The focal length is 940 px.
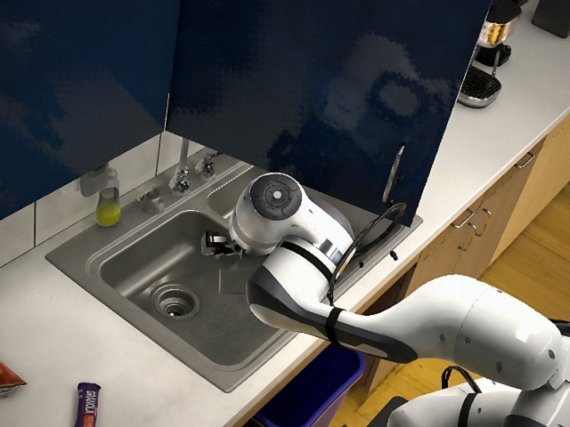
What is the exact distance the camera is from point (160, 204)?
2300mm

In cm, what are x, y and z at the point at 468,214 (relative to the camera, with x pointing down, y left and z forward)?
(0.4, -56.0, 285.3)

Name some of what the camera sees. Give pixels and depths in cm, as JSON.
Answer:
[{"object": "yellow dish soap bottle", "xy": [106, 202], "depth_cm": 219.5}, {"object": "wooden cabinet panel", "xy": [542, 153], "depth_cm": 331.1}, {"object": "purple snack bar", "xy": [84, 412], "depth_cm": 181.1}]

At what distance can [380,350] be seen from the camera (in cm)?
120.6

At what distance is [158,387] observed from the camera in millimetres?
1914

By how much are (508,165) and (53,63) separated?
5.903 feet

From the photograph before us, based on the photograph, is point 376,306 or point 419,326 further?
point 376,306

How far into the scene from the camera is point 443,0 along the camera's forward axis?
129.9cm

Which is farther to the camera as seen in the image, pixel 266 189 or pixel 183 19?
pixel 183 19

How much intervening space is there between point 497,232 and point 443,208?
0.911 metres

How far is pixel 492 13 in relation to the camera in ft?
9.268

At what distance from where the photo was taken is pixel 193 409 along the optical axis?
1.887m

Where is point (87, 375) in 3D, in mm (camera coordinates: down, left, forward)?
(330, 401, 1903)

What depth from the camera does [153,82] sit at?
1510 millimetres

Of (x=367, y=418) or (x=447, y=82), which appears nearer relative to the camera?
(x=447, y=82)

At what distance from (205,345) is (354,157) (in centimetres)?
85.0

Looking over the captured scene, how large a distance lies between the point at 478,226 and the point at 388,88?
1.736 m

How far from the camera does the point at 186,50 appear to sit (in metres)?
1.506
